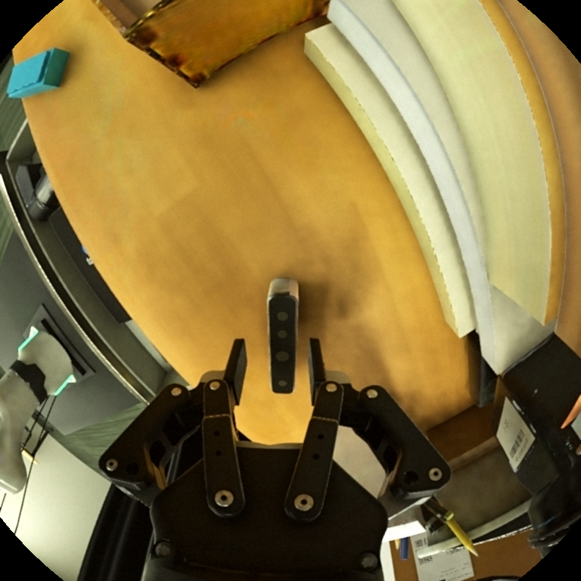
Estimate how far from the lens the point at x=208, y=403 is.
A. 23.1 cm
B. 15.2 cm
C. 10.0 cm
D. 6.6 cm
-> C.
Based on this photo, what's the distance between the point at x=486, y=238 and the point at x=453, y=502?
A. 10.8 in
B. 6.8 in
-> A.
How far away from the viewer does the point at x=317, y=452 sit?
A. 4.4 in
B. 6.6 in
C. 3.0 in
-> C.
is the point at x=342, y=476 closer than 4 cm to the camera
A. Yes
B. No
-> B.
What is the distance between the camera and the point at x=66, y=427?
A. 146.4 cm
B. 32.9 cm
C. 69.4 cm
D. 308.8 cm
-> C.
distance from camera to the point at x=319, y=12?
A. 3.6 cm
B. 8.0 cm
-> B.
